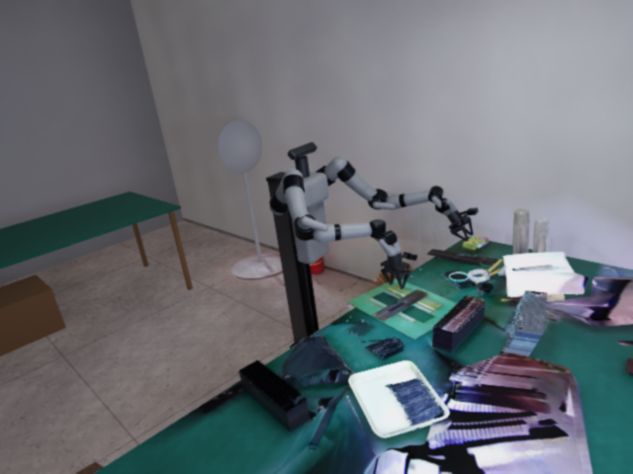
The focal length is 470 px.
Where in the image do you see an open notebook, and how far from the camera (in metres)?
(550, 283), 1.820 metres

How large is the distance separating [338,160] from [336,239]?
0.526m

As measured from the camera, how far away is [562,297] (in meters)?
1.783

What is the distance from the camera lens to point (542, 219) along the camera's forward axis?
6.685ft

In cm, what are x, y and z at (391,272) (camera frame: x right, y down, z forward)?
(28.9, 13.6, 183.6)

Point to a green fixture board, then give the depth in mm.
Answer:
(395, 322), 1833 mm

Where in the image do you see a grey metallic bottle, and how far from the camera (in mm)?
(523,225), 2101 mm

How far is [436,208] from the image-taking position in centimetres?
219.9

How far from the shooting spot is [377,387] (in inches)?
59.01

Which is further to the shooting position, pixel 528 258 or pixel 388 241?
pixel 528 258

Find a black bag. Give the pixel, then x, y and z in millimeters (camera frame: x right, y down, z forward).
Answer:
(312, 357), at (-15, 413, 1615)

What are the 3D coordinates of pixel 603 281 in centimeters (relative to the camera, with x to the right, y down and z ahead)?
(114.3, 17.9, 188.4)

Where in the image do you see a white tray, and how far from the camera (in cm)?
(369, 382), 152.5 cm

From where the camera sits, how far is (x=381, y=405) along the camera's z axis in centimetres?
142.3

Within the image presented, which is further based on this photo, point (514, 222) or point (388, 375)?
point (514, 222)

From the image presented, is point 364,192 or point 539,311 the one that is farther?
point 364,192

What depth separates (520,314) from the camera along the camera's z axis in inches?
63.85

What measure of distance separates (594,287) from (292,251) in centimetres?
131.0

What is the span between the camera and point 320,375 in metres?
1.532

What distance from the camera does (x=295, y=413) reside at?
4.480 feet

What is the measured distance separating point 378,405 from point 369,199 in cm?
112.5

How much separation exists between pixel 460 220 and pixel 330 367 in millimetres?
1010
